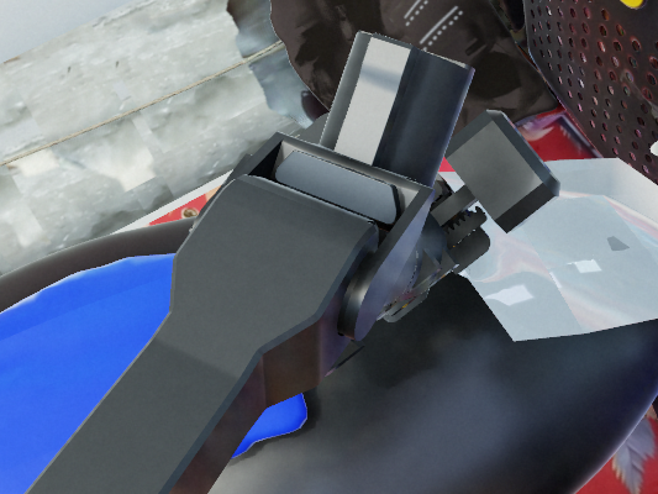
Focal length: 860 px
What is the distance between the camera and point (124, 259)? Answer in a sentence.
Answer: It's roughly 0.639 metres from the lens.
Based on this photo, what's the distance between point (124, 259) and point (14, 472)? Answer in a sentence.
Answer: The distance is about 0.168 metres.
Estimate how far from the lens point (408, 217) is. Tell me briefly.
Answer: Estimated at 0.345 metres.
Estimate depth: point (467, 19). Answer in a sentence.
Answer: It's about 0.945 metres away.
